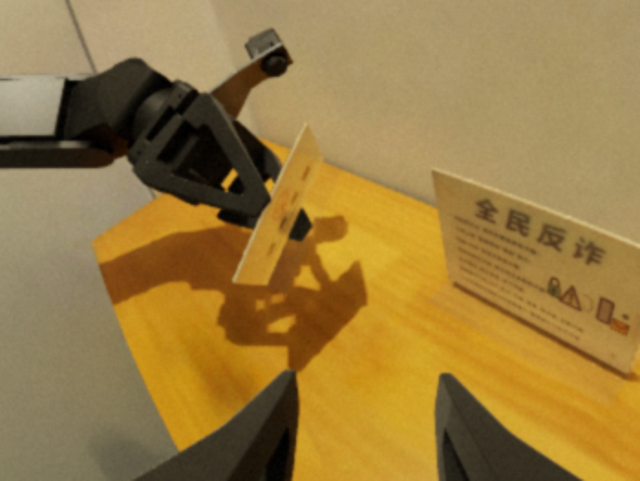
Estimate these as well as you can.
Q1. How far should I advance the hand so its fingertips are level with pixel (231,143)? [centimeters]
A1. 15.7 cm

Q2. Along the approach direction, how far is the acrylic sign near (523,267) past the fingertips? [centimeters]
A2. 14.2 cm

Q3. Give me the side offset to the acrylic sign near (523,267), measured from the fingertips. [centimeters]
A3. right 9.2 cm

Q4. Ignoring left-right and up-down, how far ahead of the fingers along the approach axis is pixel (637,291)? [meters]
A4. 0.082 m

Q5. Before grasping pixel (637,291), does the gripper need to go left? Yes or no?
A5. no

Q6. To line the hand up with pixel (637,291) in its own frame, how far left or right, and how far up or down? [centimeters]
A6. right 13.4 cm / down 2.5 cm

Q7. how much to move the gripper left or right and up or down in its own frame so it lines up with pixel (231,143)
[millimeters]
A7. left 81 mm / up 31 mm

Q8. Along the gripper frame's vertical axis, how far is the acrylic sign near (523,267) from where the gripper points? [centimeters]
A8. down 4.1 cm

